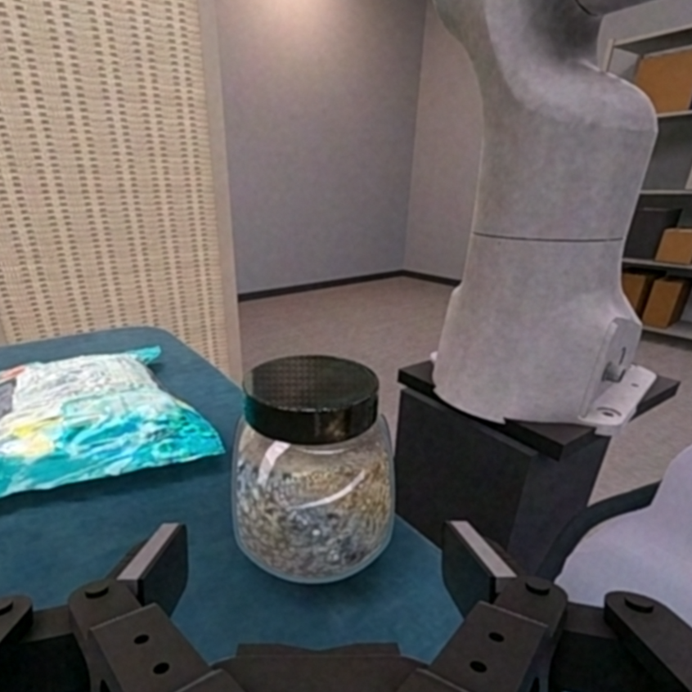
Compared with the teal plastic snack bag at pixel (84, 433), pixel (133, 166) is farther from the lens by 55.9 cm.
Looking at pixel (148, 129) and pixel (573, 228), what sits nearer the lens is pixel (573, 228).
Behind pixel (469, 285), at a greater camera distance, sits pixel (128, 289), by 49.7 cm.
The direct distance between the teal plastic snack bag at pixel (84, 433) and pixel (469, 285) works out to 31.5 cm.
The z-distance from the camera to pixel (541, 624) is 7.6 cm.
